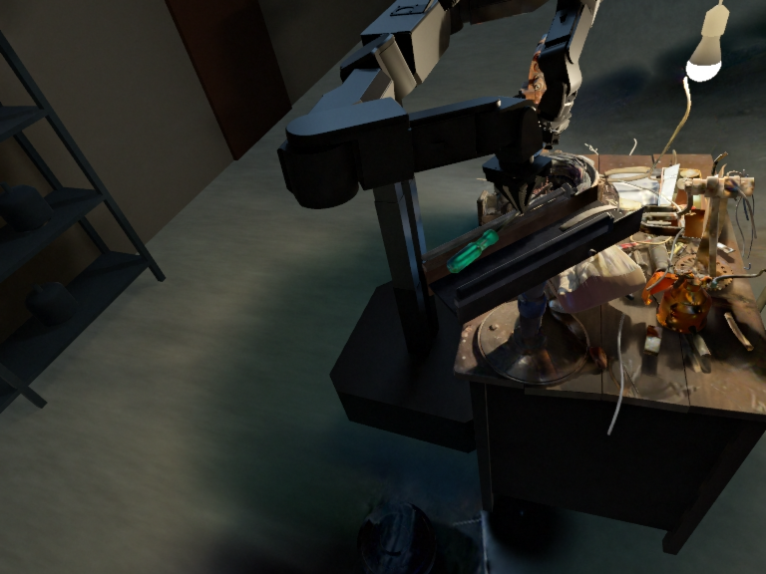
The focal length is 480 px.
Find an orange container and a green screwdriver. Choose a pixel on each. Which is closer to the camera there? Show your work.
Orange container: at (680, 317), depth: about 103.1 cm
Green screwdriver: at (458, 262), depth: about 82.1 cm
Comparison: 82.1 < 103.1
Answer: green screwdriver
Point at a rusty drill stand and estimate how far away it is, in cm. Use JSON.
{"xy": [734, 189], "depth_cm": 97.9}
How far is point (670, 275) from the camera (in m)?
1.027
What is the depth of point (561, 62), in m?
1.061
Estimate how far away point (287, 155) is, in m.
0.655
